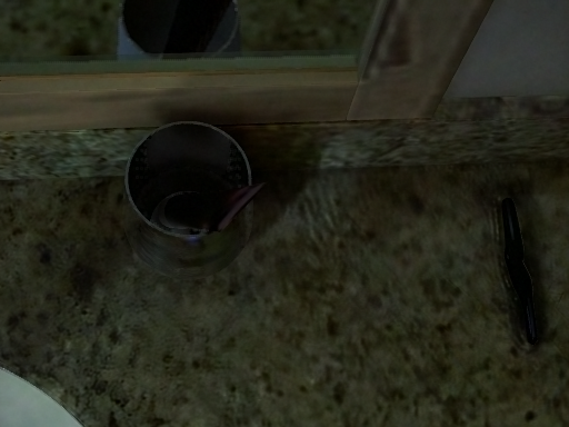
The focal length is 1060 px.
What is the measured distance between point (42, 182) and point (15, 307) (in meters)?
0.10

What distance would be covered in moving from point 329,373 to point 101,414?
0.16 meters

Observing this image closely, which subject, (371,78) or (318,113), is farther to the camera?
(318,113)

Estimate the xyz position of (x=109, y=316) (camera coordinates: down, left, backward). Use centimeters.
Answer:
(7.2, 12.3, -74.6)

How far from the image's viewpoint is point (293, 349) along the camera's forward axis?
2.461ft

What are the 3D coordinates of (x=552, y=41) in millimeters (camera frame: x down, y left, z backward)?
(-110, -171, -679)

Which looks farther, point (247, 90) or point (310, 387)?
point (310, 387)

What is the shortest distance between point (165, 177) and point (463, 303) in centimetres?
23.5

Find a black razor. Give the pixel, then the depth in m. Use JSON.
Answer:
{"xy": [516, 241], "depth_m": 0.782}

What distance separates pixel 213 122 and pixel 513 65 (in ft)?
0.67

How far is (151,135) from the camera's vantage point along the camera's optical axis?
26.67 inches

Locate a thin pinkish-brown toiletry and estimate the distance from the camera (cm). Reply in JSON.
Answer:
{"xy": [230, 201], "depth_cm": 65.4}

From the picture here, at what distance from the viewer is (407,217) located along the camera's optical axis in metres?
0.79

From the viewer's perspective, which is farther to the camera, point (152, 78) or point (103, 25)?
point (152, 78)

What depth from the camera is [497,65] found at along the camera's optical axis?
0.70 m

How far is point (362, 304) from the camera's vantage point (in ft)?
2.52

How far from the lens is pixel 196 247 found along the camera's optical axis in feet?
2.20

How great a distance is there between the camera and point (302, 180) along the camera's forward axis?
0.80 metres

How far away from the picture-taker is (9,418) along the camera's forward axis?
33.70 inches
